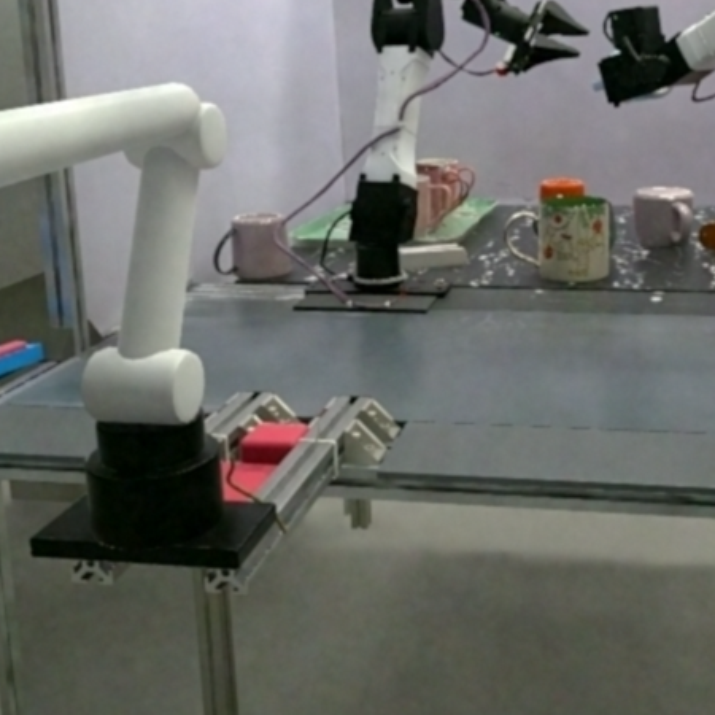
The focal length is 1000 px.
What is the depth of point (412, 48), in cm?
139.1
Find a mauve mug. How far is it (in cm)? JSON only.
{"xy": [664, 224], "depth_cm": 165.2}
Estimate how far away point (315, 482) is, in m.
0.807
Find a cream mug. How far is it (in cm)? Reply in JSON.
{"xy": [560, 239], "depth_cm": 142.7}
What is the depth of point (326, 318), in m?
1.275
